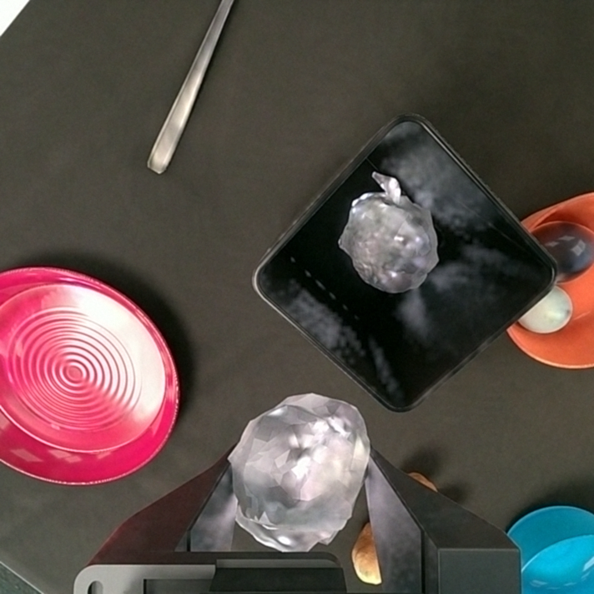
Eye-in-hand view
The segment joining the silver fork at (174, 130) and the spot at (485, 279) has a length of 22.3 centimetres.
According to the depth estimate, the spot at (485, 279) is 21.0 centimetres from the camera.
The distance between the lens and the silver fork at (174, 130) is 27.2 centimetres.
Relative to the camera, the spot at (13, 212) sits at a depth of 29.2 centimetres.
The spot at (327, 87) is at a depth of 26.6 centimetres.
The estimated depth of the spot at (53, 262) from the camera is 30.2 centimetres.
